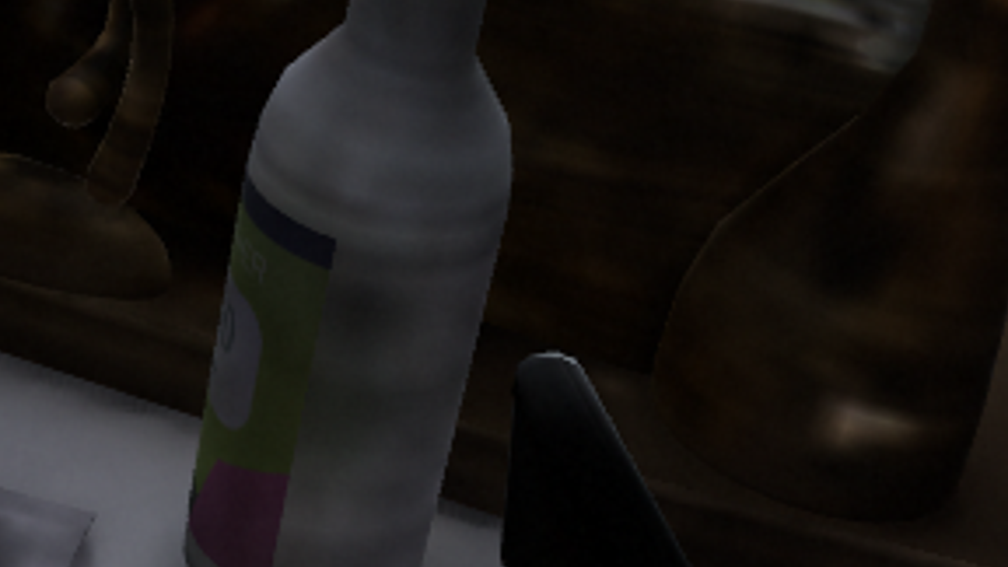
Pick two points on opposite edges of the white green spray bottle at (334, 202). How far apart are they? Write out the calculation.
Real span: about 6.2 cm
Endpoints: (245, 180), (500, 244)
Span in pixels = sqrt((500 - 245)^2 + (244 - 180)^2) = 263 px
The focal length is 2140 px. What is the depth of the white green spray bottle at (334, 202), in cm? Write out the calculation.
Depth = focal length * real span / span in pixels = 2140 * 6.2 / 263 = 50.4 cm
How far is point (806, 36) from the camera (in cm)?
63.1
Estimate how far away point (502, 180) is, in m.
0.52
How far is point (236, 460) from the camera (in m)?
0.54
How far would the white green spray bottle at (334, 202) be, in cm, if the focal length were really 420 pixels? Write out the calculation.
Depth = focal length * real span / span in pixels = 420 * 6.2 / 263 = 9.9 cm
